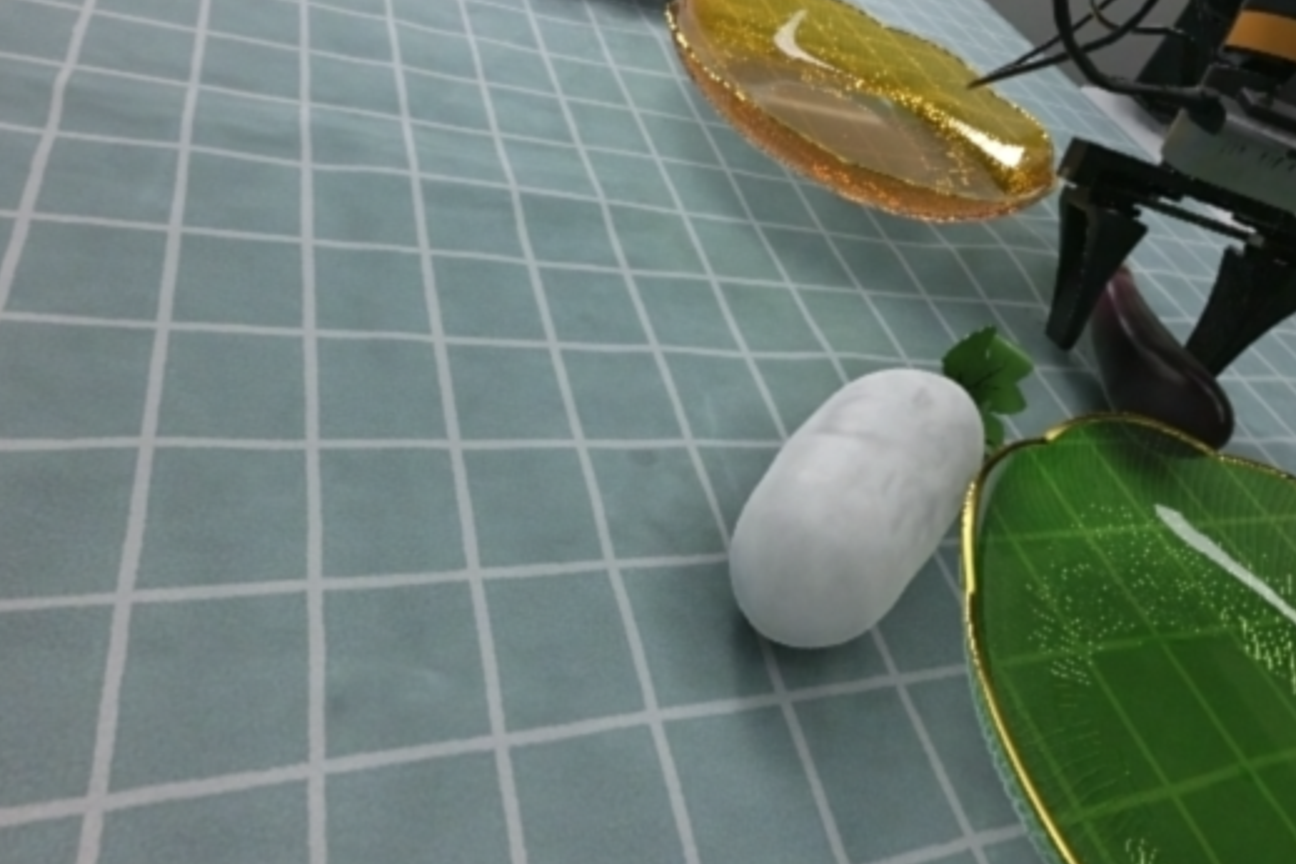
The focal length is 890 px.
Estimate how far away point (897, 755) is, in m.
0.250
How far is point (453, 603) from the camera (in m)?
0.234
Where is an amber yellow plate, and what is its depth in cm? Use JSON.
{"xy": [795, 61], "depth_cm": 59.4}
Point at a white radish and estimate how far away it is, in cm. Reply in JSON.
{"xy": [787, 553], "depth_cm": 24.0}
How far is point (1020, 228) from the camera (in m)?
0.532
